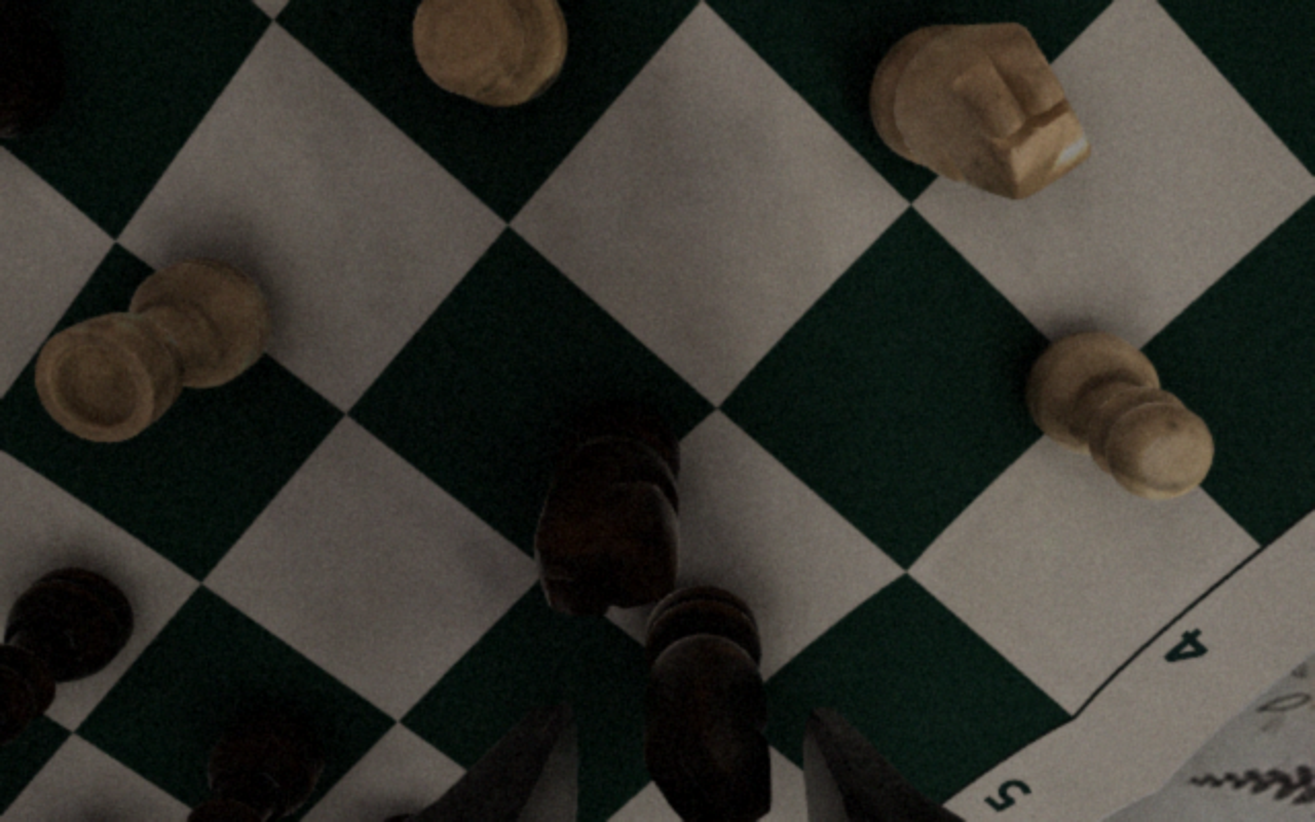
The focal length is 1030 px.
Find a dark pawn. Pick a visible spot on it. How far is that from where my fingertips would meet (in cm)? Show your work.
Where the fingertips would meet: at (676, 695), depth ≈ 13.9 cm
Dark pawn: at (70, 636), depth ≈ 14.8 cm
Ahead = object depth − fingertip depth = 14.8 − 13.9 = 0.9 cm
Right of the fingertips ≈ -8.6 cm
Down from the fingertips ≈ -0.6 cm
Total distance = √(ahead² + right² + down²) = √(0.9² + (-8.6)² + (-0.6)²) = 8.7 cm
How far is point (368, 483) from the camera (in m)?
0.15
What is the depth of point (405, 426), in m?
0.15
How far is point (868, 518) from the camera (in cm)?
14.8
